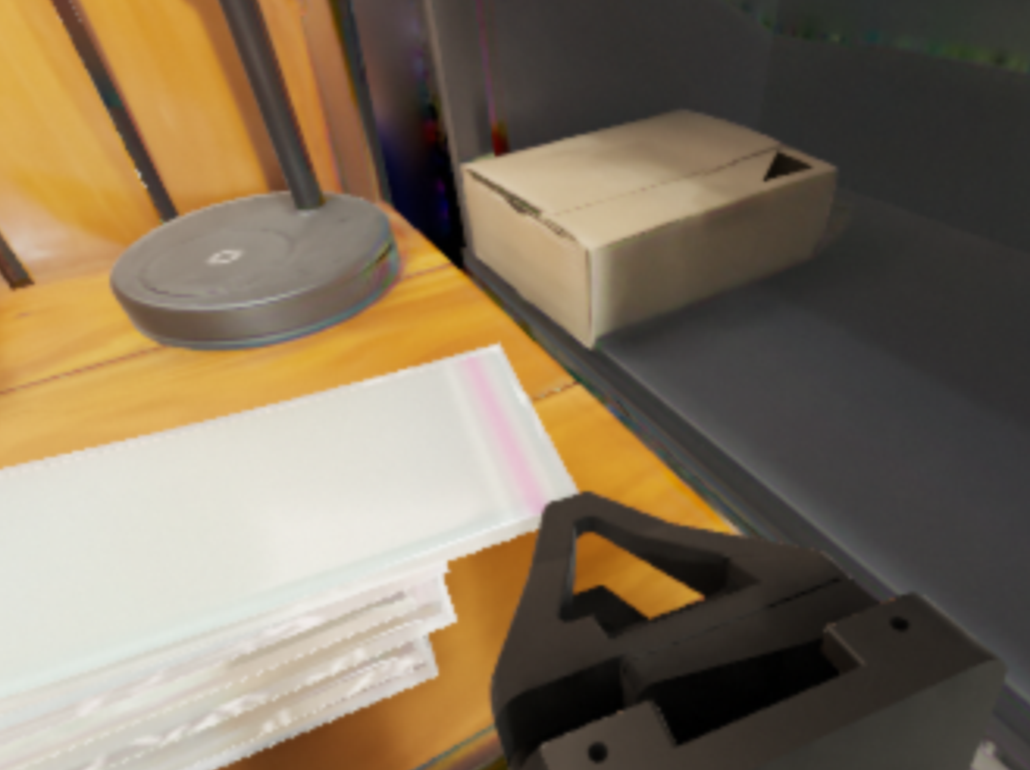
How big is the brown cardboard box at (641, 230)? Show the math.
Actual size ≈ 23.5 cm
Endpoints: (492, 268), (835, 181)
Apparent size = √((835 - 492)² + (268 - 181)²) = 354 px
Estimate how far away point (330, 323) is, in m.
0.339
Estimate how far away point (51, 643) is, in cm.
15.1
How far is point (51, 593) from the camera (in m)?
0.162
